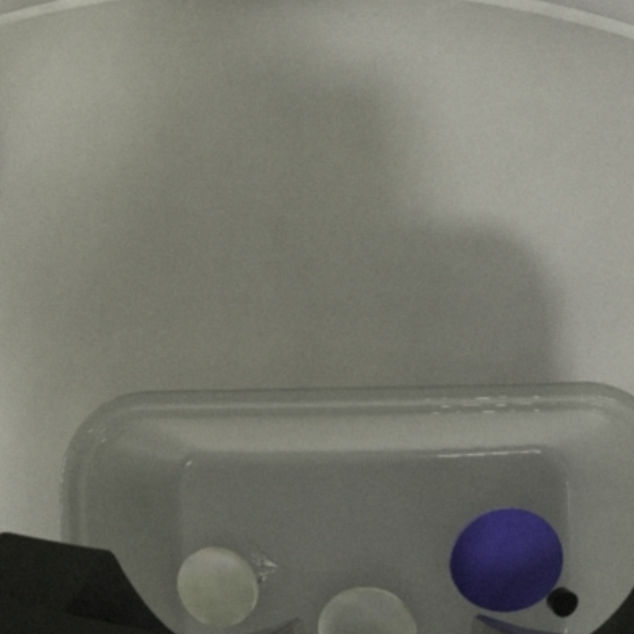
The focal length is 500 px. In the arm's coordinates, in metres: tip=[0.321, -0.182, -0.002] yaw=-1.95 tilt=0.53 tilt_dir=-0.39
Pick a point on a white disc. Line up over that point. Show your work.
White disc: at (216, 594)
Spot straight below the gripper: (388, 621)
Error right in the picture ≈ -0.059 m
Error up in the picture ≈ 0.007 m
Picture right, in the arm's axes = (cos(yaw), sin(yaw)) = (cos(-1.95), sin(-1.95)) = (-0.370, -0.929)
Picture up, in the arm's axes = (-sin(yaw), cos(yaw)) = (0.929, -0.370)
Move = error right · picture right + error up · picture up = -0.059 · (-0.370, -0.929) + 0.007 · (0.929, -0.370) = (0.028, 0.052) m
New position = tip + move = (0.321, -0.182) + (0.028, 0.052) = (0.349, -0.130) m
Length of the move = √(0.028² + 0.052²) = 0.059 m
Lined up to begin with (within 0.02 m)? 0.059 ≥ 0.02, so no
